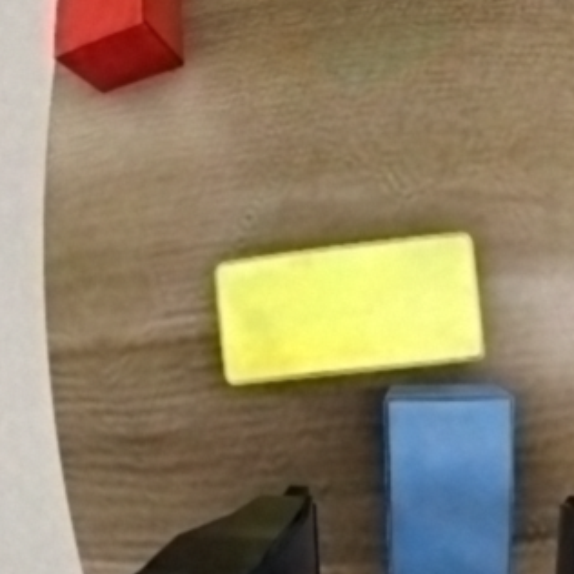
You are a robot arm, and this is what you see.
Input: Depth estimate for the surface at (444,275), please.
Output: It's roughly 12.4 cm from the lens.
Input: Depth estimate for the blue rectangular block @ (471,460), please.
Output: It's roughly 11.7 cm from the lens.
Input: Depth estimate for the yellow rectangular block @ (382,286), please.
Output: It's roughly 12.7 cm from the lens.
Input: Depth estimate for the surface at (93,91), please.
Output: It's roughly 18.3 cm from the lens.
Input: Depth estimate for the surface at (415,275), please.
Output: It's roughly 12.5 cm from the lens.
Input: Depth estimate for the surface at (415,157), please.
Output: It's roughly 15.6 cm from the lens.
